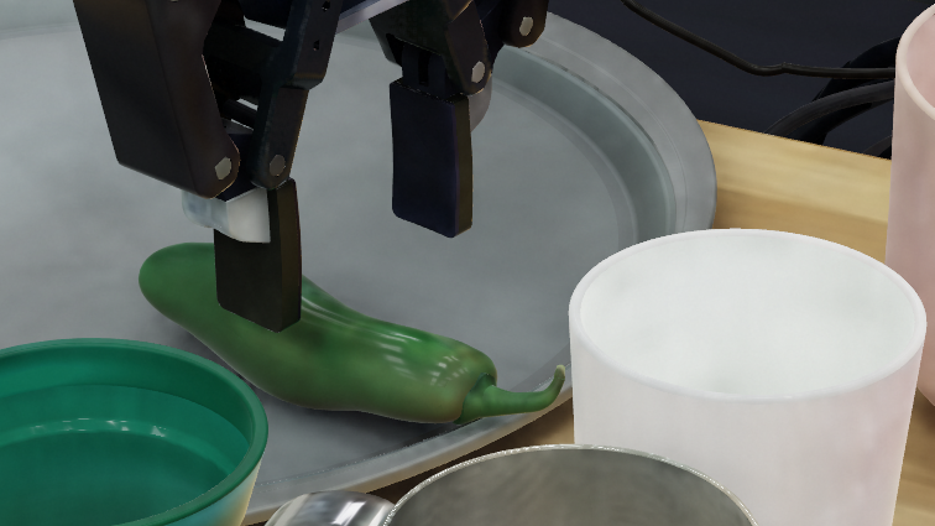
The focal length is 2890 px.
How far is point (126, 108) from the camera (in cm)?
63.7
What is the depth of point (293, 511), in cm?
53.8
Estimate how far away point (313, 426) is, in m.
0.71
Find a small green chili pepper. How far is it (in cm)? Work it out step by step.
Position in the image: (374, 360)
Endpoints: (322, 409), (357, 310)
Size in pixels = sqrt((357 - 322)**2 + (409 - 310)**2) = 105 px
Physical size ~ 2.6 cm
Depth = focal length * physical size / size in pixels = 2890 * 2.6 / 105 = 71.6 cm
